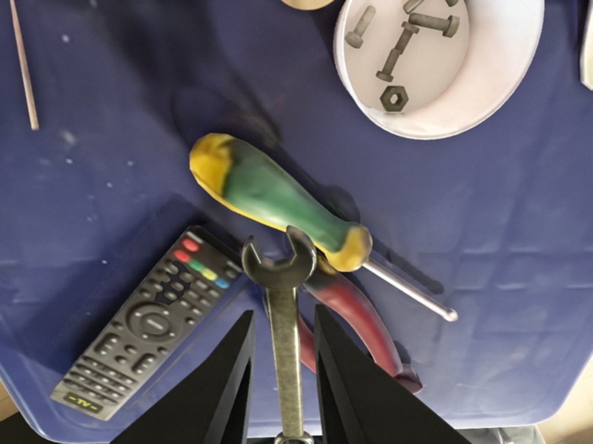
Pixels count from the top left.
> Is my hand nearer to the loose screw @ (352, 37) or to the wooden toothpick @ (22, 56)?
the loose screw
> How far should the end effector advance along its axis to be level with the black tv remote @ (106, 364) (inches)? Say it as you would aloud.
two inches
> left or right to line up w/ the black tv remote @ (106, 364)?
left
